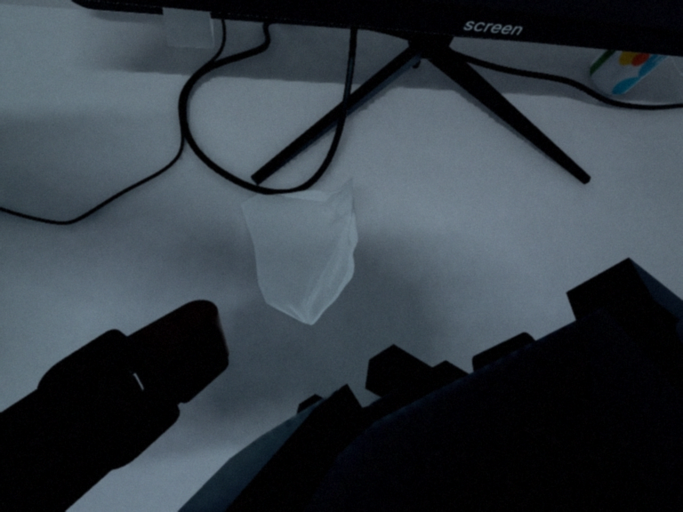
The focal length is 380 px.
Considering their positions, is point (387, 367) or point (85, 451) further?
point (85, 451)

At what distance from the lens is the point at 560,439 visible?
15mm

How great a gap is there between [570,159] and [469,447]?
438mm

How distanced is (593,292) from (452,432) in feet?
0.057

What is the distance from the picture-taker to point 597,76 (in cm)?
43.8

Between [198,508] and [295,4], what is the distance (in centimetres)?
26.1

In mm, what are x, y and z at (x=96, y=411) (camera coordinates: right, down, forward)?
(-68, 43, 106)

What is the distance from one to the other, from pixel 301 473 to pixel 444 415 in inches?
0.69

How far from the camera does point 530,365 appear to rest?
0.021 meters

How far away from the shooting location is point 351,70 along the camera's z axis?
0.998 ft

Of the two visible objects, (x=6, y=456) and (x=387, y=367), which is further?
(x=6, y=456)

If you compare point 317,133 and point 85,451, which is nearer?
point 85,451

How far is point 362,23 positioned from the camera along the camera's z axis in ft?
0.809

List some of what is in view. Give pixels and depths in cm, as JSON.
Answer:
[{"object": "translucent plastic bag", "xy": [320, 267], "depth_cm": 24.5}, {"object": "thin black wire", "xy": [96, 208], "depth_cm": 27.5}]

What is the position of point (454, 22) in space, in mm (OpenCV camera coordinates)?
(76, -157, 255)

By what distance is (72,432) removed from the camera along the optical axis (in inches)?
4.00

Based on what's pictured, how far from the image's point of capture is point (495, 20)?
0.258m

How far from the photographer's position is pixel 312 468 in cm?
3.5
